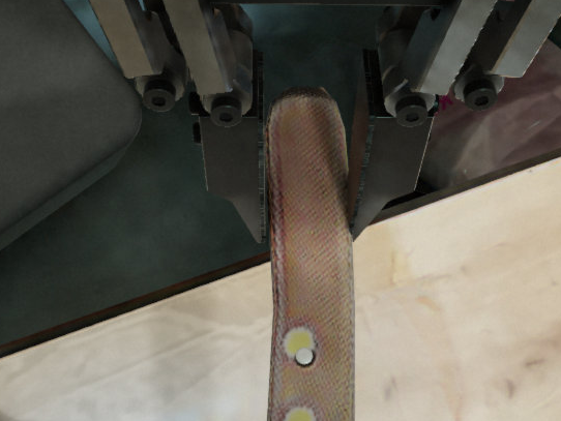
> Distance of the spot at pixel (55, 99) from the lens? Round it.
1.01m
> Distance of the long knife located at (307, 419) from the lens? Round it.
0.19m
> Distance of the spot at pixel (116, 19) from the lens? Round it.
0.12m
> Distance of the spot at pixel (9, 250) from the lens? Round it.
1.20m
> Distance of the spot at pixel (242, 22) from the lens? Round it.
0.15m
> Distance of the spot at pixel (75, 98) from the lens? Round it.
1.02m
